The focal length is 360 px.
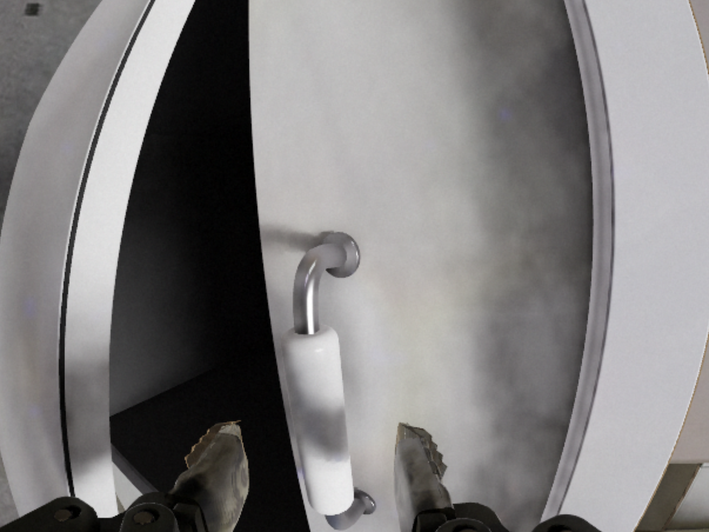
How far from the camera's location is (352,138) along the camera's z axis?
11.4 cm

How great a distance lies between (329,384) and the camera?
106 mm

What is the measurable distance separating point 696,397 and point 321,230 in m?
0.282

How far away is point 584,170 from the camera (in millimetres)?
79

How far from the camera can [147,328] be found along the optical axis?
26.48 inches

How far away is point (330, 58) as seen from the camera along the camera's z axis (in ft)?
0.365

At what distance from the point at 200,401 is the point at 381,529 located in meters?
0.637

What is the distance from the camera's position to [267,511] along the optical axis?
384 mm

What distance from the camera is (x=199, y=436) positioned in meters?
0.548

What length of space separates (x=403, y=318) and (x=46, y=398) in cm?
12.7

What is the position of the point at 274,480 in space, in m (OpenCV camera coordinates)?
(-0.114, 0.308, 0.445)

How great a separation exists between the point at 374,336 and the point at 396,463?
0.045 m

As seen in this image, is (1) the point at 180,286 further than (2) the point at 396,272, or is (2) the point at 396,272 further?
(1) the point at 180,286

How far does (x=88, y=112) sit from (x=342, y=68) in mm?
91

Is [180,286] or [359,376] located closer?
[359,376]

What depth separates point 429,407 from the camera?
0.118 m

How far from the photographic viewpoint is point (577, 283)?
86 mm

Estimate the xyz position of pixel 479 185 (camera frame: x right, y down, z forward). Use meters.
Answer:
(0.035, -0.023, 0.096)

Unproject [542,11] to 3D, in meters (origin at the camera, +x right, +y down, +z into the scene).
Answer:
(0.053, -0.071, 0.074)

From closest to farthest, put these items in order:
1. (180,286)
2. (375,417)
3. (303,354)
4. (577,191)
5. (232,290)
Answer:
(577,191) → (303,354) → (375,417) → (180,286) → (232,290)

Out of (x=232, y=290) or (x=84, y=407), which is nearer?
(x=84, y=407)

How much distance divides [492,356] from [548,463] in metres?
0.046

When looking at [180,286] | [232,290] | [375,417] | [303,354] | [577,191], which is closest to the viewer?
[577,191]
